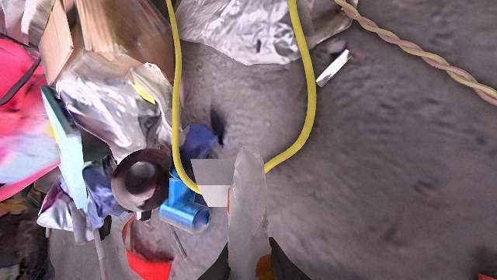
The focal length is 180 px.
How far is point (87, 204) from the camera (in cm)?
30.3
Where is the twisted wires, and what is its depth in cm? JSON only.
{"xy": [408, 47], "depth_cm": 14.3}
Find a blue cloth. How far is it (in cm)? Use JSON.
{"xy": [96, 182], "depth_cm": 26.2}
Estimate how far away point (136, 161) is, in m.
0.229
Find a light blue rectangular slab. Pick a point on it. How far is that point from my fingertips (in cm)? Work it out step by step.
Where the fingertips would meet: pixel (252, 258), depth ~ 12.1 cm
Light blue rectangular slab: pixel (73, 177), depth ~ 25.6 cm
Ahead = object depth - fingertip depth = 25.6 - 12.1 = 13.5 cm
Right of the fingertips ~ -24.6 cm
Down from the fingertips ~ -2.5 cm
Total distance = sqrt(ahead**2 + right**2 + down**2) = sqrt(13.5**2 + (-24.6)**2 + (-2.5)**2) = 28.2 cm
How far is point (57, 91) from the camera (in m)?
0.248
